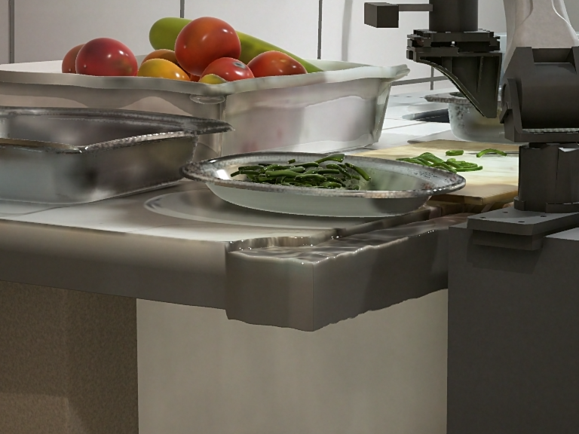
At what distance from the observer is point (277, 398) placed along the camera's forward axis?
9.605ft

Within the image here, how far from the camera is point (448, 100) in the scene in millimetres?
2281

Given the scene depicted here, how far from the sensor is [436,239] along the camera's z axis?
167.7 centimetres

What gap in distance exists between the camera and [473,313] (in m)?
1.65

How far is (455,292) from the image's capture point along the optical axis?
1.66 meters

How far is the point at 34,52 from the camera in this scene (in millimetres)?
2392

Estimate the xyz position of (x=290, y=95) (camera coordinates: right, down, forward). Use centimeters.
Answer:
(0.1, -14.6, 212.9)

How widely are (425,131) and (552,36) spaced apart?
0.82m

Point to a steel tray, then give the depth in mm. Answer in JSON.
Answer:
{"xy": [65, 166], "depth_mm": 1765}

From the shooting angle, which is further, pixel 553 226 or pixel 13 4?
pixel 13 4

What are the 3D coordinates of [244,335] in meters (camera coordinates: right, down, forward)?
(-0.072, 0.190, 2.838)

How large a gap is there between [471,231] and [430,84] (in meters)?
1.56

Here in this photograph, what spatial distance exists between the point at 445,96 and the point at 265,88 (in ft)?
1.09

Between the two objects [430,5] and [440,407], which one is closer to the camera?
[430,5]

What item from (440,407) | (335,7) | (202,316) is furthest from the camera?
(440,407)

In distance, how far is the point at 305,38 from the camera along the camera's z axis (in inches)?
113.15

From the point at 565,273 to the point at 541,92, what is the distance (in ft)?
0.57

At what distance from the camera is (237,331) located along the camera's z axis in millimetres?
2820
